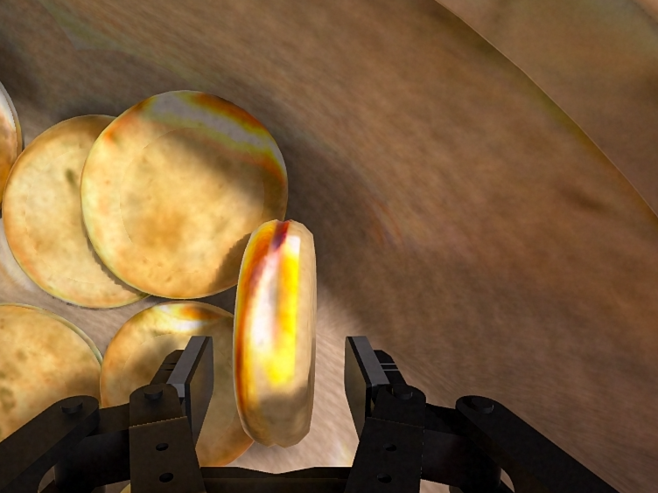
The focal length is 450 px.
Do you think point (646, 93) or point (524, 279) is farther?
point (524, 279)

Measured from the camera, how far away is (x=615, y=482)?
15.8cm

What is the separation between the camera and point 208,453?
0.737ft

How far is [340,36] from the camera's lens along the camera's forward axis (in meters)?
0.14

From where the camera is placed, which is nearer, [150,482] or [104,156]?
[150,482]

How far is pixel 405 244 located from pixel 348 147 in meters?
0.05

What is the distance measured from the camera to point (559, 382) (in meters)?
0.17

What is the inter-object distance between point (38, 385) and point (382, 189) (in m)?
0.20

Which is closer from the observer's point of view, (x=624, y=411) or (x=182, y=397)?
(x=182, y=397)

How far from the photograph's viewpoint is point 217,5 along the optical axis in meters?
0.16

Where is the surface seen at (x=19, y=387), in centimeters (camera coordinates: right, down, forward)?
(-16.4, 7.5, 22.3)

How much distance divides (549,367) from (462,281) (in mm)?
46

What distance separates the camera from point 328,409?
9.46 inches

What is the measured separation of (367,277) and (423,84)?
120 mm

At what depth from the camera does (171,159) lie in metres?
0.19

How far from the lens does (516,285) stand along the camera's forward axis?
0.18 m

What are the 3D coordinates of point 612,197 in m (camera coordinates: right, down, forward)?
(0.071, -0.012, 0.122)

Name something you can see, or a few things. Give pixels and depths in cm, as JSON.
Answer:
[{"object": "golden pastry", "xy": [270, 355], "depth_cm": 15.0}]
